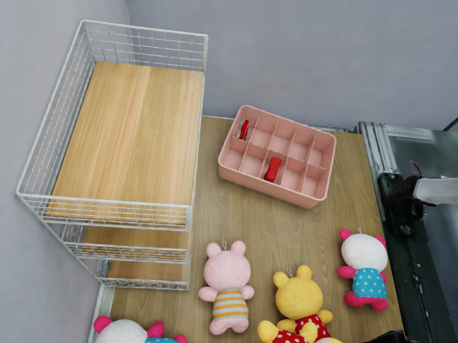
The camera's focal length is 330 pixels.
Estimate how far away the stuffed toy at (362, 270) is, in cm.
80.6
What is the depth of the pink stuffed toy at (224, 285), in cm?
72.0
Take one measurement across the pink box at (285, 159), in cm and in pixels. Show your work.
True span ~ 31.3 cm
Edges: (226, 138), (330, 175)
Apparent span = sqrt((330 - 226)**2 + (175 - 138)**2) = 110 px
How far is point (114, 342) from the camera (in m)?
0.657
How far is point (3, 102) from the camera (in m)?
0.334
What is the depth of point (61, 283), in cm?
53.8
